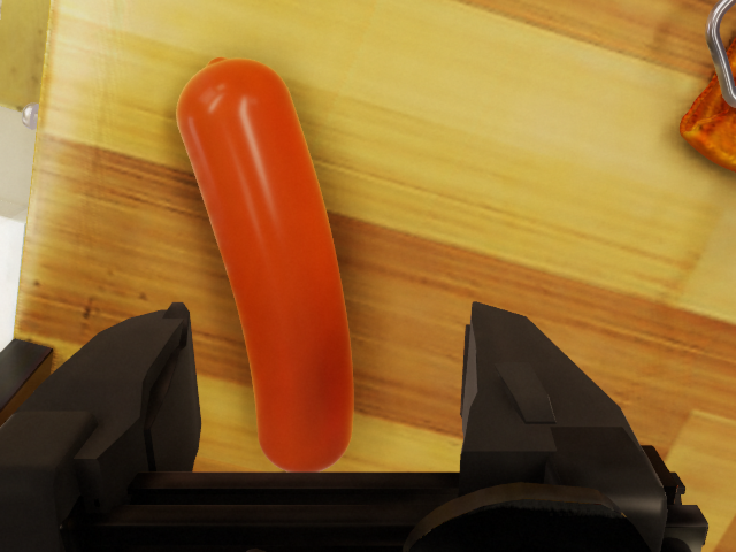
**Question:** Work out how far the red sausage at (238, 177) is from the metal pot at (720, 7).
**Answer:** 11.2 centimeters

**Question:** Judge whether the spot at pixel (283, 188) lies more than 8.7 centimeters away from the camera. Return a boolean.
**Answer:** true

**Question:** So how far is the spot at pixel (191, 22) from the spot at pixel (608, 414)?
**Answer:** 13.3 centimeters

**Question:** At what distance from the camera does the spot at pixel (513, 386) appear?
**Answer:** 9.7 centimeters

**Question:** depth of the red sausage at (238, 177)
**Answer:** 15.4 centimeters

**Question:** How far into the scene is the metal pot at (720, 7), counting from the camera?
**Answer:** 15.1 centimeters

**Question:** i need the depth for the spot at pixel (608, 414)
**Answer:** 9.3 centimeters

